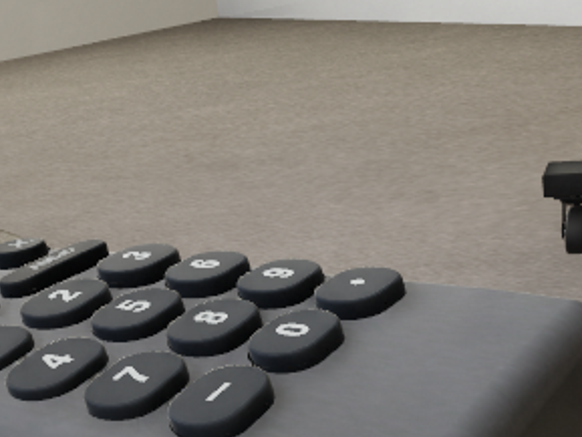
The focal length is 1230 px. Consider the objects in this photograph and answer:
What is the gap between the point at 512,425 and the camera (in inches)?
4.29

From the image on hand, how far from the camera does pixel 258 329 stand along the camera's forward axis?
127 millimetres

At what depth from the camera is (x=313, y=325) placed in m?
0.123

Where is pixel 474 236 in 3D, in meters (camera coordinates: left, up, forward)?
(-0.251, -0.025, 1.682)

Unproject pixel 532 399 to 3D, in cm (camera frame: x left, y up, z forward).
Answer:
(-2.2, -1.7, 11.3)

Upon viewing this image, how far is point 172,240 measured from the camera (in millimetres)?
1847

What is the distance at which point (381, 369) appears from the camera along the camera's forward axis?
0.116 metres

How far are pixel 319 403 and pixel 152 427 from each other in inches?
0.60

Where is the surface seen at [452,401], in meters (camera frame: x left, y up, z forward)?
(-0.014, -0.016, 0.109)

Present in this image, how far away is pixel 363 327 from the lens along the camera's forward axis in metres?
0.126

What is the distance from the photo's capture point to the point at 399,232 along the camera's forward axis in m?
1.743

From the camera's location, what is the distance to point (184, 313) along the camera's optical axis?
13.3 centimetres

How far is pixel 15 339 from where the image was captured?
128 mm
